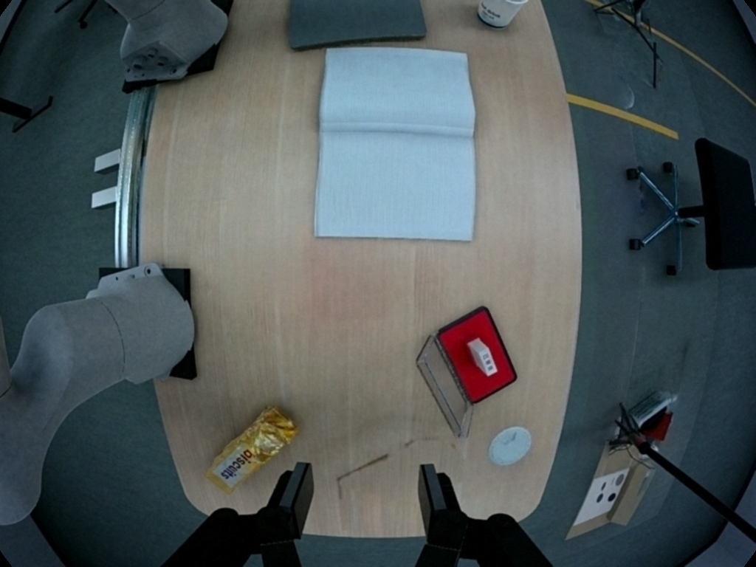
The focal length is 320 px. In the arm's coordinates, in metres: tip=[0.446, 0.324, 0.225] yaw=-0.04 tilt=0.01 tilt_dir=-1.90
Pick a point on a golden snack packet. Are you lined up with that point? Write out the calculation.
Golden snack packet: pixel (227, 467)
Spot straight below the gripper: (373, 339)
Error right in the image ≈ -0.228 m
Error up in the image ≈ -0.206 m
Image right, in the arm's axes = (cos(yaw), sin(yaw)) = (cos(-0.04), sin(-0.04)) = (0.999, -0.040)
Image up, in the arm's axes = (-sin(yaw), cos(yaw)) = (0.040, 0.999)
Move = error right × image right + error up × image up = -0.228 × (0.999, -0.040) + (-0.206) × (0.040, 0.999) = (-0.236, -0.197) m
New position = tip + move = (0.446, 0.324) + (-0.236, -0.197) = (0.210, 0.127) m
Distance to move = √((-0.236)² + (-0.197)²) = 0.307 m
Lined up (within 0.02 m)? 0.307 ≥ 0.02, so no
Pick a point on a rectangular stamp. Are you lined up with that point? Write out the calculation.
Rectangular stamp: pixel (475, 348)
Spot straight below the gripper: (373, 339)
Error right in the image ≈ 0.125 m
Error up in the image ≈ 0.001 m
Image right, in the arm's axes = (cos(yaw), sin(yaw)) = (cos(-0.04), sin(-0.04)) = (0.999, -0.040)
Image up, in the arm's axes = (-sin(yaw), cos(yaw)) = (0.040, 0.999)
Move = error right × image right + error up × image up = 0.125 × (0.999, -0.040) + 0.001 × (0.040, 0.999) = (0.125, -0.004) m
New position = tip + move = (0.446, 0.324) + (0.125, -0.004) = (0.571, 0.320) m
Distance to move = √(0.125² + (-0.004)²) = 0.125 m
Lined up (within 0.02 m)? 0.125 ≥ 0.02, so no
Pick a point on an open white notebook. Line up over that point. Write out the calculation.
Open white notebook: pixel (416, 97)
Spot straight below the gripper: (373, 339)
Error right in the image ≈ 0.057 m
Error up in the image ≈ 0.332 m
Image right, in the arm's axes = (cos(yaw), sin(yaw)) = (cos(-0.04), sin(-0.04)) = (0.999, -0.040)
Image up, in the arm's axes = (-sin(yaw), cos(yaw)) = (0.040, 0.999)
Move = error right × image right + error up × image up = 0.057 × (0.999, -0.040) + 0.332 × (0.040, 0.999) = (0.070, 0.329) m
New position = tip + move = (0.446, 0.324) + (0.070, 0.329) = (0.516, 0.653) m
Distance to move = √(0.070² + 0.329²) = 0.336 m
Already lined up (within 0.02 m)? 0.336 ≥ 0.02, so no
